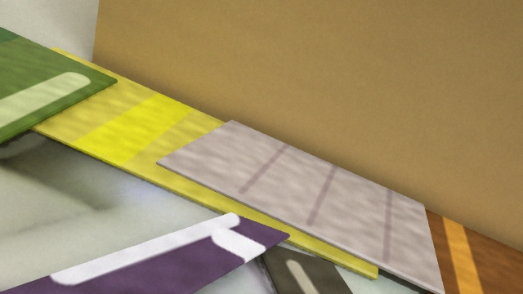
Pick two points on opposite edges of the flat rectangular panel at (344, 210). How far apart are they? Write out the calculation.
Real span: about 13.3 cm
Endpoints: (194, 140), (435, 252)
Span in the image = sqrt((435 - 194)^2 + (252 - 140)^2) = 266 px
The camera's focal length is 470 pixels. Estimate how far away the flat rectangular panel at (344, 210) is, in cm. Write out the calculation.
Distance from the camera = focal length * real span / span in the image = 470 * 13.3 / 266 = 23.5 cm
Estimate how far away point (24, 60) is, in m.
0.26
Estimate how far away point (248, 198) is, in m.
0.21
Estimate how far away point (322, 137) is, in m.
0.28
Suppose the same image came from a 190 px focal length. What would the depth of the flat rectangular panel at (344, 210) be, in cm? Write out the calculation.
Distance from the camera = focal length * real span / span in the image = 190 * 13.3 / 266 = 9.5 cm
